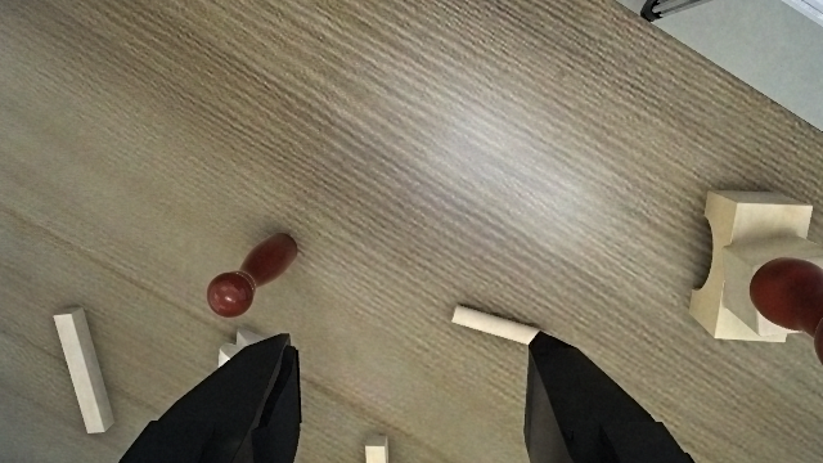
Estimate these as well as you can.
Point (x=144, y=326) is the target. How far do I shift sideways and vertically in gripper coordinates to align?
Left 14.2cm / down 6.4cm
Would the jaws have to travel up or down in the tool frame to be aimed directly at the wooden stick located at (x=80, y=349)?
Down
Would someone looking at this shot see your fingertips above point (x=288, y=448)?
Yes
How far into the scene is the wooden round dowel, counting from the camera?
Around 27.7cm
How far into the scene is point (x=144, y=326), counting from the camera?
Around 30.4cm
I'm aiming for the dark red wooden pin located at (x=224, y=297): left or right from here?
Left
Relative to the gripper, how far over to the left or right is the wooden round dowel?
Right 5.6cm
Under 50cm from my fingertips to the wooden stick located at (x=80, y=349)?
Yes
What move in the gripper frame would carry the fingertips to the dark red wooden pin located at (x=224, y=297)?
Left 7.0cm / down 1.5cm / forward 8.2cm
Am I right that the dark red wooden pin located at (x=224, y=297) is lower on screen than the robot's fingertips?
No
